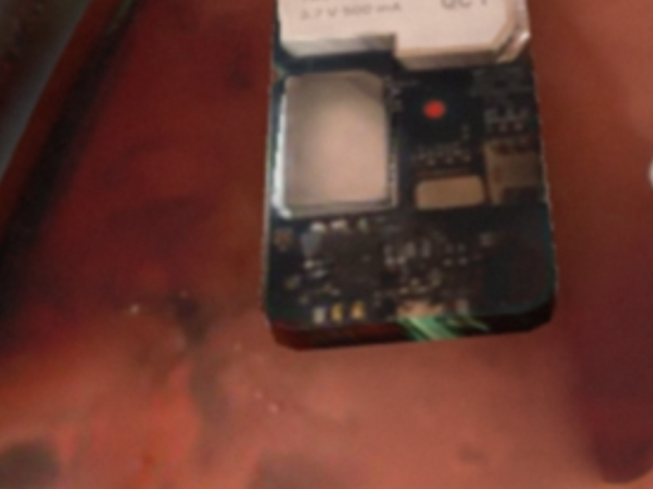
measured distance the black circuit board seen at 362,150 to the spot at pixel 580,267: 40 millimetres.
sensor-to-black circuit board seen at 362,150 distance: 211 millimetres.
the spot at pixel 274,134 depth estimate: 218 millimetres.
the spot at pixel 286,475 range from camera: 194 millimetres.
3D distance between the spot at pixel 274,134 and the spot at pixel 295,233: 20 millimetres.
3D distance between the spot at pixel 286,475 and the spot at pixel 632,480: 49 millimetres.
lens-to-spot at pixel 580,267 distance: 203 millimetres.
